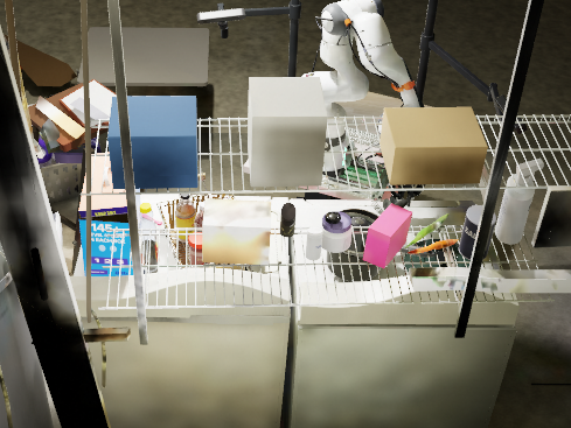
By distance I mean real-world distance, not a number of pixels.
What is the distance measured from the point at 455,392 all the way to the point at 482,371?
0.421 feet

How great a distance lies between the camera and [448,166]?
2219 mm

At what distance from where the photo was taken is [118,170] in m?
2.153

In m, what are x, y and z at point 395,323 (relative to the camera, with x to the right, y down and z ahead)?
(0.336, 0.336, 2.851)

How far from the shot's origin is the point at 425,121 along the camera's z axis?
2.261 m

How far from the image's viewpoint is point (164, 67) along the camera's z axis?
4430 mm

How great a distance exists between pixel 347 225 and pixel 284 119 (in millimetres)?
577

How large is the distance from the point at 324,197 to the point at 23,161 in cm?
167.9

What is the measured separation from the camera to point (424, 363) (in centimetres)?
296.9

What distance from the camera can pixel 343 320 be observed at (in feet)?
9.296

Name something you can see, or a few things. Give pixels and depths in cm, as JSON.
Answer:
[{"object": "white bottle", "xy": [510, 234], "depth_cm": 267.1}, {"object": "off-white bar", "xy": [550, 279], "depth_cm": 254.1}, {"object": "pink box", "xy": [382, 236], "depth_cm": 251.9}]

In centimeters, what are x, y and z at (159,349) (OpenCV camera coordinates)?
(-39.8, 42.8, 293.1)

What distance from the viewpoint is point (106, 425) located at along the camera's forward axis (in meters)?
2.710

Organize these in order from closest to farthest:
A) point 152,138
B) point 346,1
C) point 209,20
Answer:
point 152,138 → point 346,1 → point 209,20

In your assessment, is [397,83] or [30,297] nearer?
[30,297]

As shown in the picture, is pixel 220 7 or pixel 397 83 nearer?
pixel 397 83

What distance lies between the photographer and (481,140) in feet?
7.253

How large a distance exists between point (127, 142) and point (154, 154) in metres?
0.082
